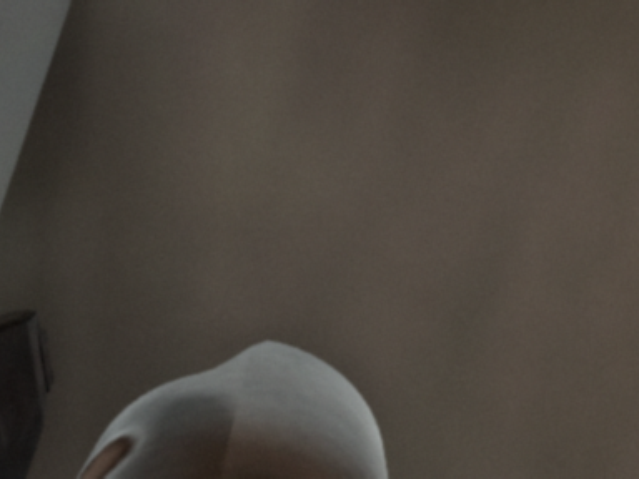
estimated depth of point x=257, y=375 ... 5.1 inches
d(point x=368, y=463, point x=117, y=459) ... 1.8 inches
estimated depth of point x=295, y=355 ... 5.6 inches
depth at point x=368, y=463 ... 4.8 inches
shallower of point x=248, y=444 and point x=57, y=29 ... point x=248, y=444
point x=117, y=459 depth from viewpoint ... 4.2 inches
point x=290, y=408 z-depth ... 4.7 inches
